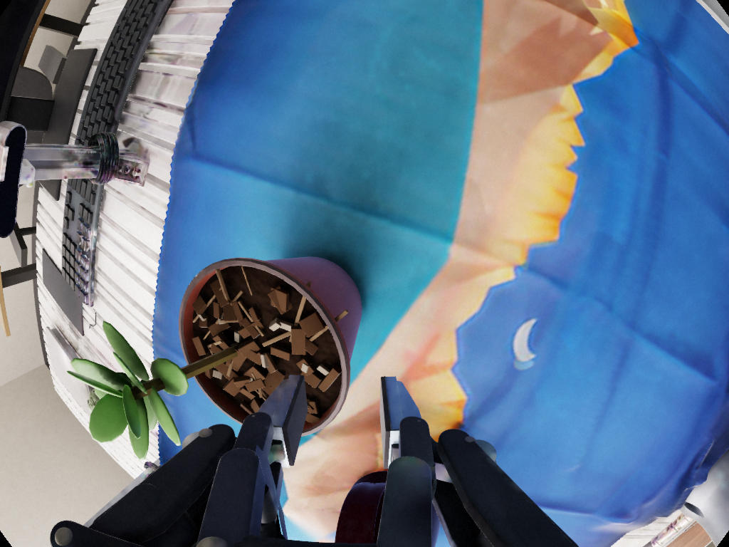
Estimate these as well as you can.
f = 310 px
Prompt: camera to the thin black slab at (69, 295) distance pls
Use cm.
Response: Approximately 35.7 cm.

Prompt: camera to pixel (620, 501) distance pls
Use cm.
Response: Approximately 22.3 cm.

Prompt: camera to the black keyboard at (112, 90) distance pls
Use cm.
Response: Approximately 24.1 cm.

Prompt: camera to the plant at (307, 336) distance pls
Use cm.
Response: Approximately 14.8 cm.

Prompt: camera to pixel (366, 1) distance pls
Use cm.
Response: Approximately 18.8 cm.

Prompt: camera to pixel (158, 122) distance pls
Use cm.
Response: Approximately 25.5 cm.

